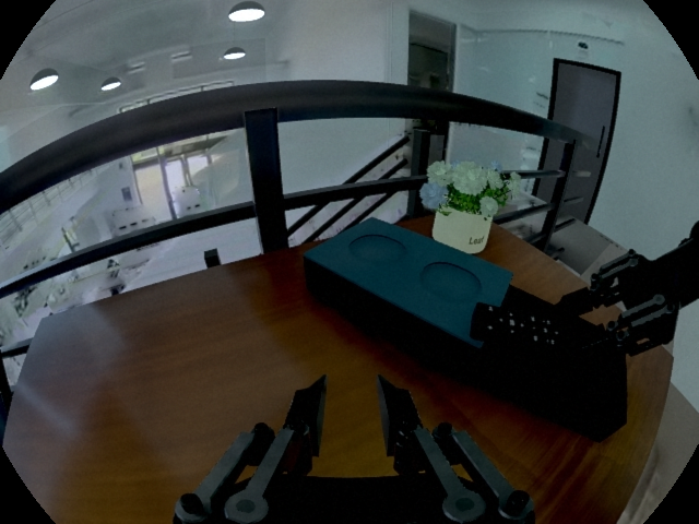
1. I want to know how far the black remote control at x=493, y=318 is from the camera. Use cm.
Its depth is about 20.4 cm.
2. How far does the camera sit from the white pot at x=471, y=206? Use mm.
Looks like 449 mm.
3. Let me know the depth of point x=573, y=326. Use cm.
18.6 cm from the camera.
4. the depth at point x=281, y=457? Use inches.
I'd say 2.5 in.
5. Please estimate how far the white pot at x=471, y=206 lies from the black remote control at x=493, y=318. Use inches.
Looks like 11.9 in.
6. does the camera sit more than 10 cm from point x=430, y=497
no
